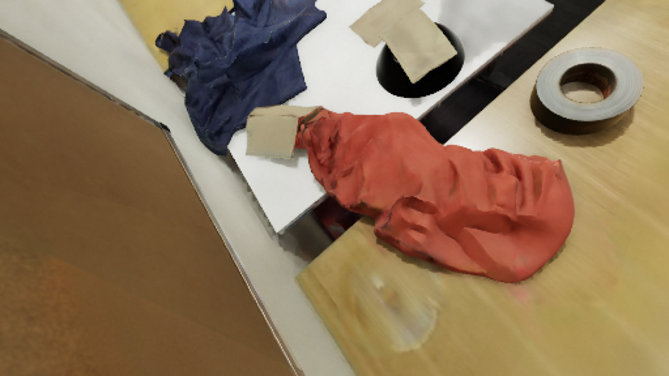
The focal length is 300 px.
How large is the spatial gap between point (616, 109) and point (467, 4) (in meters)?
0.399

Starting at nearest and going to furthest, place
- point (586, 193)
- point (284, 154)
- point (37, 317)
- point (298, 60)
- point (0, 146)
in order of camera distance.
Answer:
point (37, 317) < point (0, 146) < point (586, 193) < point (284, 154) < point (298, 60)

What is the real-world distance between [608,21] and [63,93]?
934 mm

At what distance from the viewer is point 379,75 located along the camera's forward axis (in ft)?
2.304

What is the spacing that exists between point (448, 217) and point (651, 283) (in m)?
0.288

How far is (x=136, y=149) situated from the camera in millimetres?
477

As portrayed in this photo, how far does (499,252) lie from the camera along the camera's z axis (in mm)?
484

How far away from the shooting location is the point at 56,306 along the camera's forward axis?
216 mm

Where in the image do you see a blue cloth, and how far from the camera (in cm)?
[211,63], 90.7 cm

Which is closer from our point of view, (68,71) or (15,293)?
(15,293)

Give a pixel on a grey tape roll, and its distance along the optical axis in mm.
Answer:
(608, 76), 508 mm

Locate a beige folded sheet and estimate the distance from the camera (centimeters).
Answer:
(280, 141), 71.9 centimeters

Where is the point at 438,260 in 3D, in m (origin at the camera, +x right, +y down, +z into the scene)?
(0.177, 0.124, 0.514)

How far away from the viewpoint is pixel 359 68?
74.8 cm

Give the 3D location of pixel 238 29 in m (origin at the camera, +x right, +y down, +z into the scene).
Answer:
(-0.297, -0.491, 0.931)

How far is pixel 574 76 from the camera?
54.5cm

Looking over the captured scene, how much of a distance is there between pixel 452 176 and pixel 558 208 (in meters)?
0.154

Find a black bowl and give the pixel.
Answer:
(387, 73)

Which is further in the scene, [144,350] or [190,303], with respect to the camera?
[190,303]

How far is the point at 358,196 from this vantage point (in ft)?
1.966

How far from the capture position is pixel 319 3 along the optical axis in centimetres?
88.0

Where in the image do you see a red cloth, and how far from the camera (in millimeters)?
(443, 201), 508 millimeters
